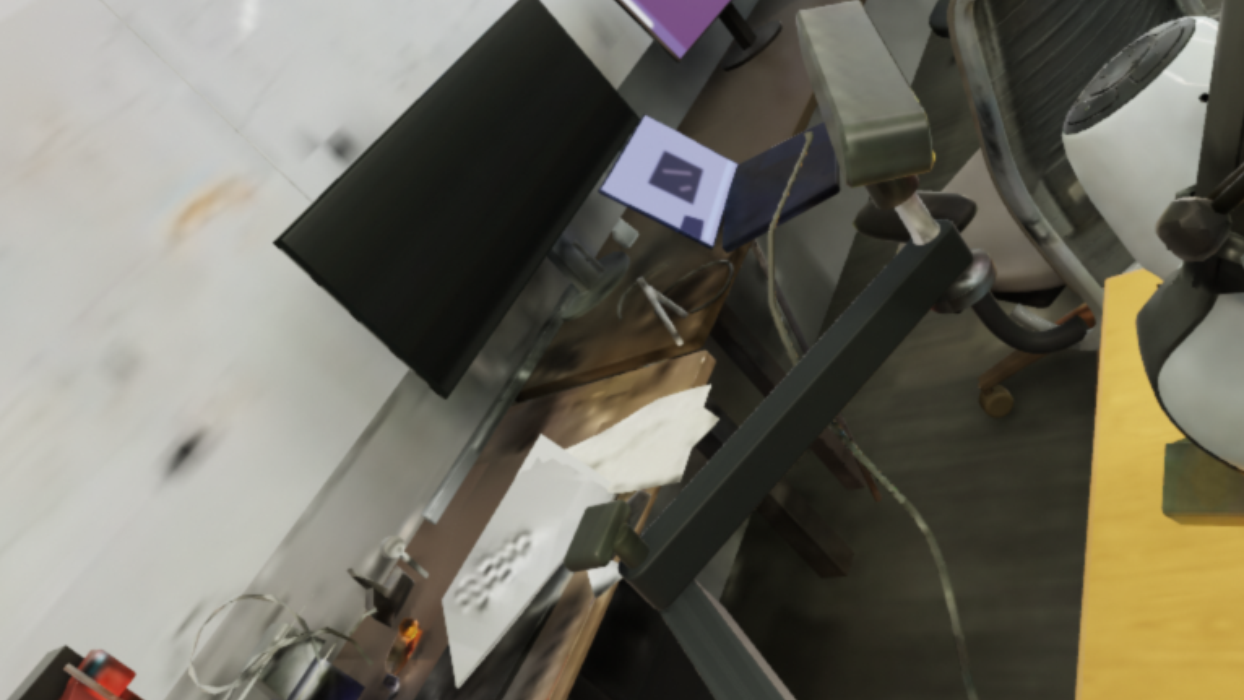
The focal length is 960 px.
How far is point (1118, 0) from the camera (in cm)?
134.3
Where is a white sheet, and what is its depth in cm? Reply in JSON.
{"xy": [539, 509], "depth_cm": 136.4}
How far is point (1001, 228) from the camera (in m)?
1.670
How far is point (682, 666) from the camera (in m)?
1.705
